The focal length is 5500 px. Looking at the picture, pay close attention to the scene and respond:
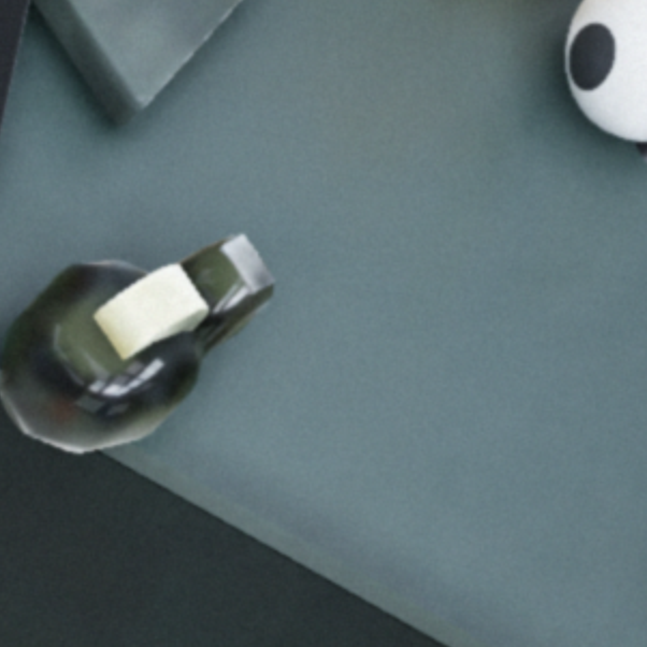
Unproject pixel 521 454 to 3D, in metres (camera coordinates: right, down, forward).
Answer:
(0.079, 0.052, 2.189)

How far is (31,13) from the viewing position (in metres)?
2.18

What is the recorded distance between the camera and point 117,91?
7.081 ft

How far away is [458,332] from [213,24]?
0.516 feet

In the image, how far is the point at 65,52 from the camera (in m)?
2.18

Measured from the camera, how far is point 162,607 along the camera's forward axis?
218.7 cm

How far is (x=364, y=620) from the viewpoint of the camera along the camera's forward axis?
215.3cm

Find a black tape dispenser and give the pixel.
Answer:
(102, 379)

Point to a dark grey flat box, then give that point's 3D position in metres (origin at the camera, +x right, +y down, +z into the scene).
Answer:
(149, 3), at (-0.069, -0.127, 2.175)

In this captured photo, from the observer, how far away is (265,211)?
218.5 cm

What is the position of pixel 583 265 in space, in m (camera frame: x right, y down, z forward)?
(0.106, -0.024, 2.247)

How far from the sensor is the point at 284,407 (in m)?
2.15

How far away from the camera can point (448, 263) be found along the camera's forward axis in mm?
2216
